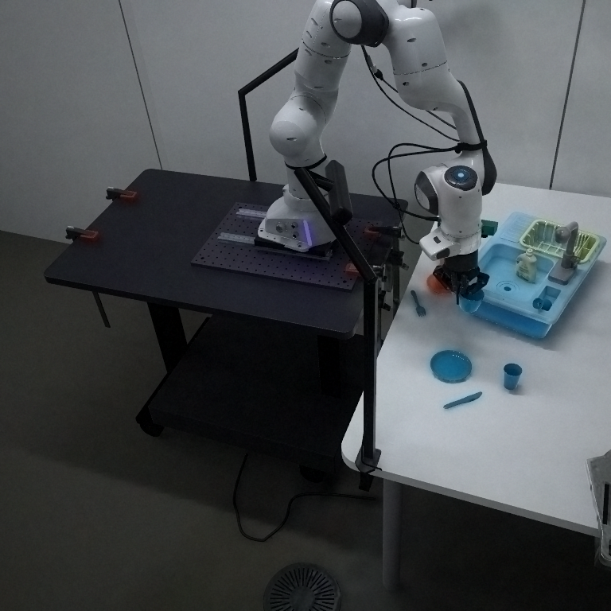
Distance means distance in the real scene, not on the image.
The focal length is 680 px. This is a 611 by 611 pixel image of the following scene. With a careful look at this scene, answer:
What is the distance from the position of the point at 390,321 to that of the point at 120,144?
1312mm

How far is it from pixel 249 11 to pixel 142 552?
1.727m

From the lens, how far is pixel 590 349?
1.663 metres

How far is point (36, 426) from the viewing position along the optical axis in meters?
2.462

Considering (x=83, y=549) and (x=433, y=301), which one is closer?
(x=433, y=301)

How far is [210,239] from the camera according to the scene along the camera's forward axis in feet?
6.308

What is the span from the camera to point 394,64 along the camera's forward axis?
1368 millimetres

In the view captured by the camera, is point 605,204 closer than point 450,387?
No

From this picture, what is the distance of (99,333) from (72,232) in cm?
90.3

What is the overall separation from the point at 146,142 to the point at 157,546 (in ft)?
5.042

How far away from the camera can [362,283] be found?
5.717 feet

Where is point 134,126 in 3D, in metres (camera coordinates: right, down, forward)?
(-0.676, -0.708, 2.685)

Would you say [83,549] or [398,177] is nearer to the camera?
[83,549]

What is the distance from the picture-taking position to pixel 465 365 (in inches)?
64.86

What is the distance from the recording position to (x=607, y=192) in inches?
84.32

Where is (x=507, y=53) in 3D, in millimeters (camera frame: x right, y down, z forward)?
(587, -733, 1980)

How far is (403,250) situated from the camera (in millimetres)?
2589
